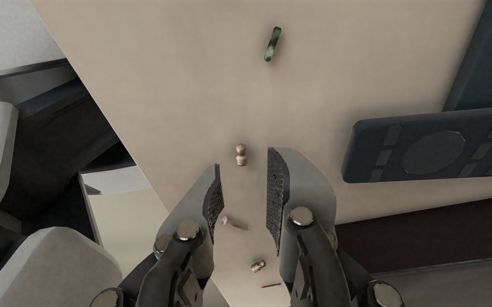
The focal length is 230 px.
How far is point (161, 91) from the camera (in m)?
0.12
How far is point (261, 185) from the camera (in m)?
0.17
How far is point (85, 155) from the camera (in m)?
0.58
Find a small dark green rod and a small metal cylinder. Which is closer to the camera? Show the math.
Small dark green rod: at (268, 59), depth ≈ 10.5 cm
Small metal cylinder: at (242, 161), depth ≈ 13.9 cm
Depths: 10.5 < 13.9
Answer: small dark green rod
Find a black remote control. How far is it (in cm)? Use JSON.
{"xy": [445, 141], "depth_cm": 11.4}
